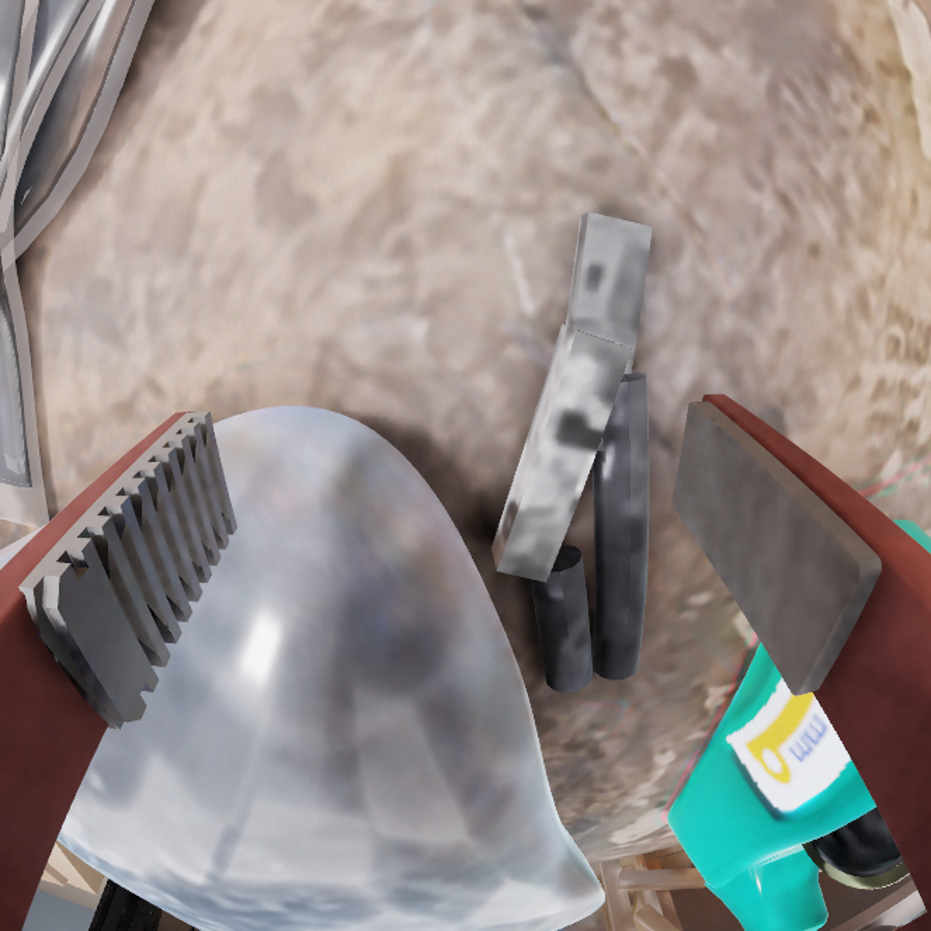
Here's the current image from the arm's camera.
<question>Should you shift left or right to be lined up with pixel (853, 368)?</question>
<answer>Right.</answer>
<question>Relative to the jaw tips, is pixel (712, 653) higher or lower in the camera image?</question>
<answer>Lower.</answer>
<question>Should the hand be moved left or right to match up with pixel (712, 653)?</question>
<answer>Right.</answer>
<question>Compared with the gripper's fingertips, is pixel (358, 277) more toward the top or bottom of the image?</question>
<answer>Top.</answer>
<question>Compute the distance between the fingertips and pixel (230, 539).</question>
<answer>64 mm.</answer>
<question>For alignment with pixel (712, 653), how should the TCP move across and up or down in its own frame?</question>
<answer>114 mm to the right, 130 mm down.</answer>
